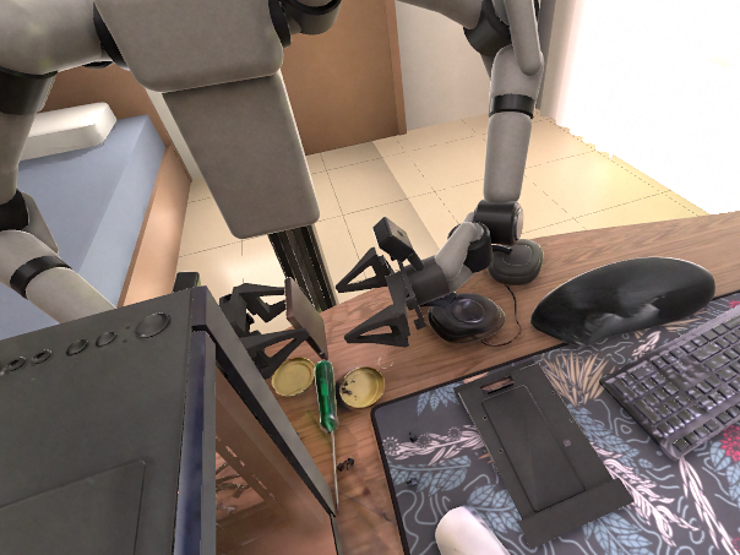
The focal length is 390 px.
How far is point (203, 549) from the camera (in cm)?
15.0
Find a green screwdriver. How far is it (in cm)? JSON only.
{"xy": [327, 386], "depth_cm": 59.2}
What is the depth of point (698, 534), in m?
0.440
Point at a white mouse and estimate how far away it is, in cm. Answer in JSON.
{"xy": [472, 554], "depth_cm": 41.1}
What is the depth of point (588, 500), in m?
0.467
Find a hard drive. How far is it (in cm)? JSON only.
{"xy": [306, 313], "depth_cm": 51.2}
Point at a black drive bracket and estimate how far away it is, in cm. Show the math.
Pixel: (537, 418)
Edge pixels: (493, 469), (579, 427)
Size in pixels = √((579 − 493)² + (469 − 427)²) = 96 px
True size ≈ 13.2 cm
Depth = focal length × true size / size in pixels = 390 × 13.2 / 96 = 53.6 cm
